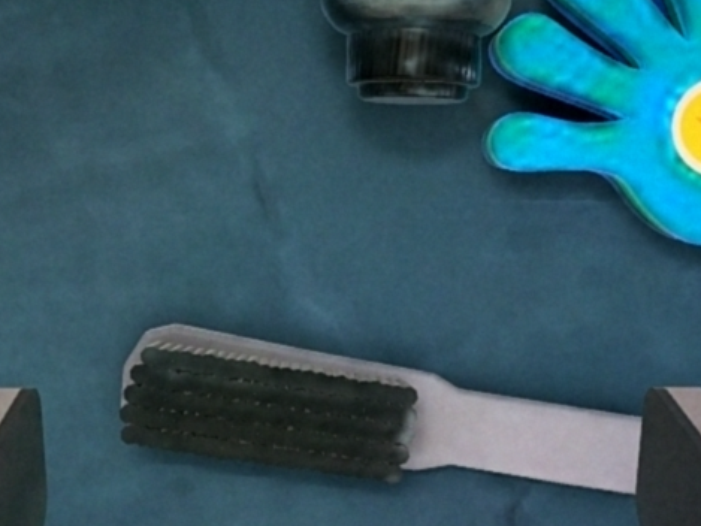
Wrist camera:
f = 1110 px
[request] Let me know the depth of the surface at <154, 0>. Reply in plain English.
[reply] It's 14.6 inches away.
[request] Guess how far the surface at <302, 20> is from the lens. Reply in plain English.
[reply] Approximately 14.7 inches.
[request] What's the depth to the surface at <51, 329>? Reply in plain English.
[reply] The camera is 14.8 inches from the surface at <51, 329>.
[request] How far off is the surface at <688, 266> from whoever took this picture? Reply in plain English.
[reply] About 15.3 inches from the camera.
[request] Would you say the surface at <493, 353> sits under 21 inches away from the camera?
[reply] yes
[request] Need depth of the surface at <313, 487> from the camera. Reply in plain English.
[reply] It's about 15.2 inches away.
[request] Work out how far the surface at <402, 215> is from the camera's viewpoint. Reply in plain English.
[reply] Roughly 15.0 inches.
